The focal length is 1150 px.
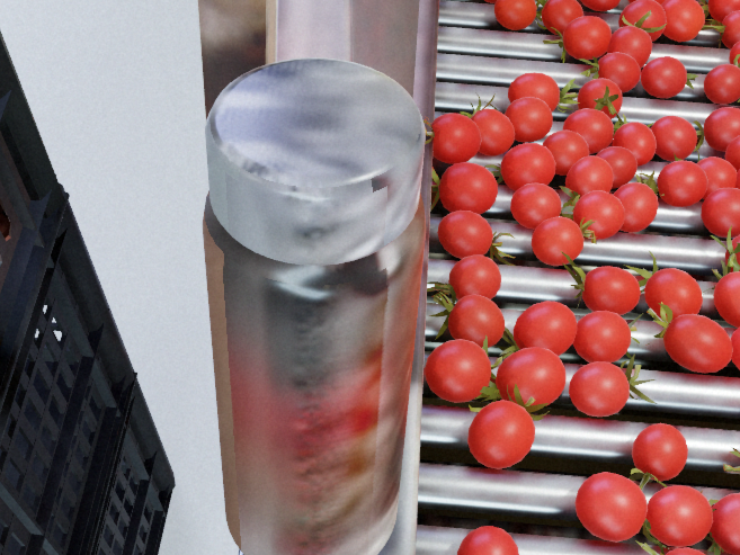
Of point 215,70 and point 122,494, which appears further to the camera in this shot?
point 122,494

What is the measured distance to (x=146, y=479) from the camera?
113.5 centimetres

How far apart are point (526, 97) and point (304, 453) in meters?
0.35

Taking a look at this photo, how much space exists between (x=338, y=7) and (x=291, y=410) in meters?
0.20

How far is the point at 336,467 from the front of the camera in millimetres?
371

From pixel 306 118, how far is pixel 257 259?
1.60 inches

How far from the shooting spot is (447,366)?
1.677ft

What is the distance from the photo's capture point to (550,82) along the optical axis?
0.67 meters

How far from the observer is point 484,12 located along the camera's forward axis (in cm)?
76.5

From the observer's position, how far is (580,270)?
0.56 m

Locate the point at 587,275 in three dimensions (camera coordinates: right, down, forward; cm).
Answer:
(10.8, -0.1, 56.8)

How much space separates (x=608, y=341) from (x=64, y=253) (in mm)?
406

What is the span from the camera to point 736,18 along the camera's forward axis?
0.74m

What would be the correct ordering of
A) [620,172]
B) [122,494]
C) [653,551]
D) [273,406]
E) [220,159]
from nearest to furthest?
[220,159]
[273,406]
[653,551]
[620,172]
[122,494]

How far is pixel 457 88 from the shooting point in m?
0.70

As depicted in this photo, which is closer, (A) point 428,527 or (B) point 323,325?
(B) point 323,325

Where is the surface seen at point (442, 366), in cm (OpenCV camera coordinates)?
(3.2, 4.0, 51.2)
